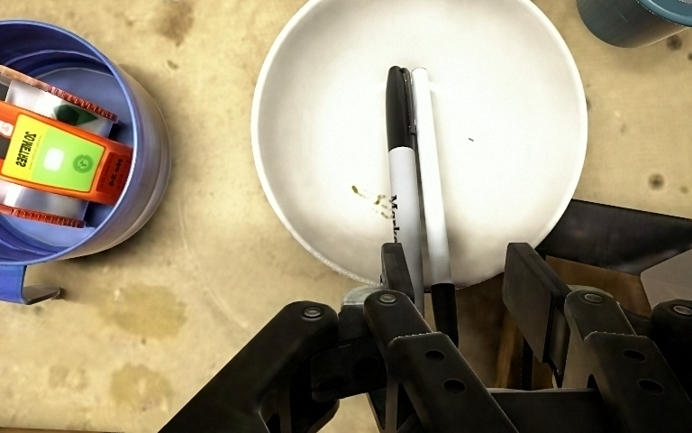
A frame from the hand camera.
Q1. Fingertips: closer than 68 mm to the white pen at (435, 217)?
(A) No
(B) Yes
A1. B

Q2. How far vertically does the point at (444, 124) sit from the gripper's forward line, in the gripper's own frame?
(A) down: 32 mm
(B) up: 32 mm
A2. B

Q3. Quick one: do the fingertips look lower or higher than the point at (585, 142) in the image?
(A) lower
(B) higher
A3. A

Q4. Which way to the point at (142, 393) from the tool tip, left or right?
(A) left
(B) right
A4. A

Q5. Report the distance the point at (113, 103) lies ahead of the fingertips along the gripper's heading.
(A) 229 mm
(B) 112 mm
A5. B

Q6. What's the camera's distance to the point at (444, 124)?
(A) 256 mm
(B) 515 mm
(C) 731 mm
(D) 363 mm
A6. A

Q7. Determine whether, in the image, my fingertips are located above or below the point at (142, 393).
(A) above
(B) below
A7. A

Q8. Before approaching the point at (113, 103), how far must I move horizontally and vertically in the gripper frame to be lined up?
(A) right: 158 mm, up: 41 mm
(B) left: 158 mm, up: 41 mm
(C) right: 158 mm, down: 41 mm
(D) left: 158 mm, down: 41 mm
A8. B

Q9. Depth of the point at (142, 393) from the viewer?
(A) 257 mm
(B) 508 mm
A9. A

